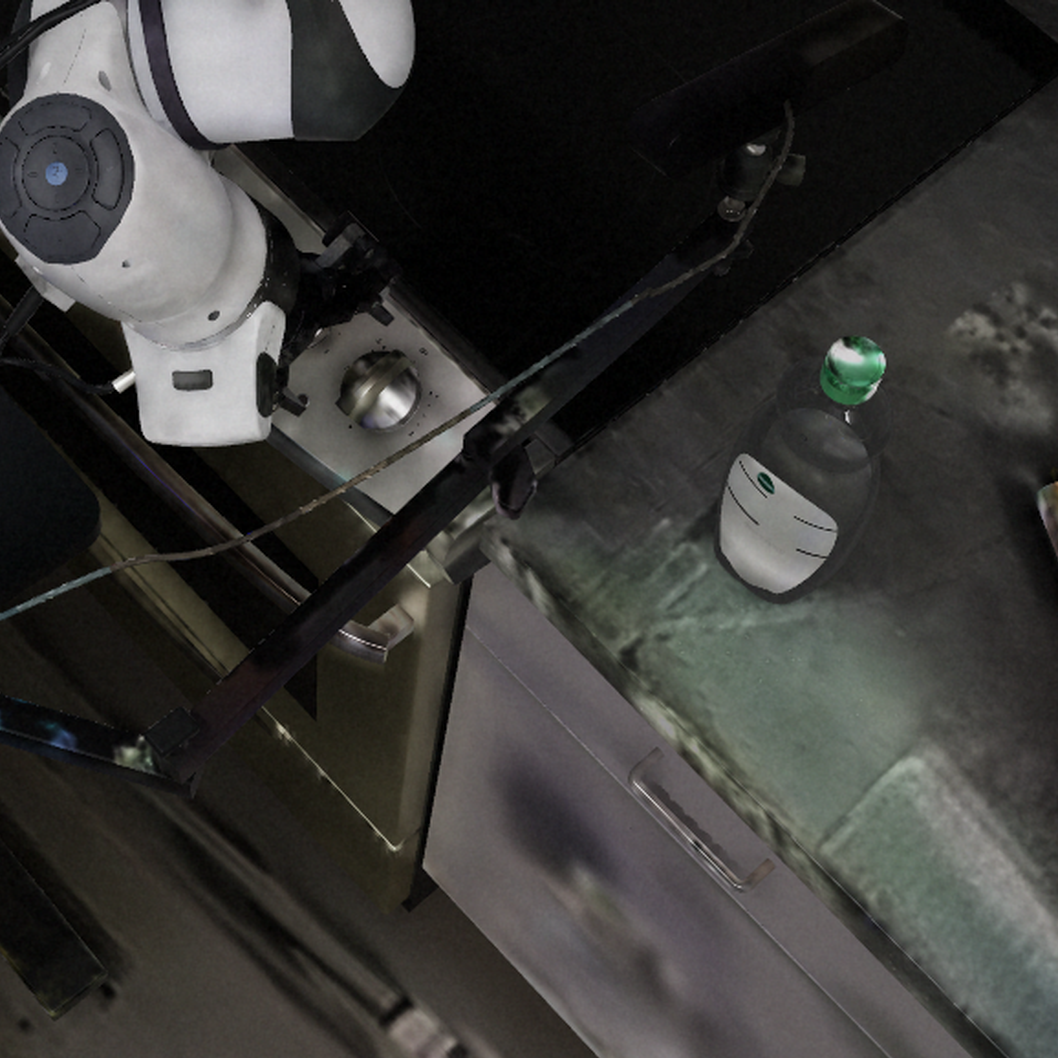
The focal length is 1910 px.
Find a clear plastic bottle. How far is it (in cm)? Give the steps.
Pixel: (826, 451)
Edges: (734, 447), (871, 516)
Span in the image = sqrt((871 - 734)^2 + (516 - 447)^2) = 153 px
Actual span ≈ 8.7 cm
Distance = focal length * actual span / span in the image = 1910 * 8.7 / 153 = 108.6 cm
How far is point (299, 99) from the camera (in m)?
0.852
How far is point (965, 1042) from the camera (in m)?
1.088
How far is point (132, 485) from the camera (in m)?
1.659
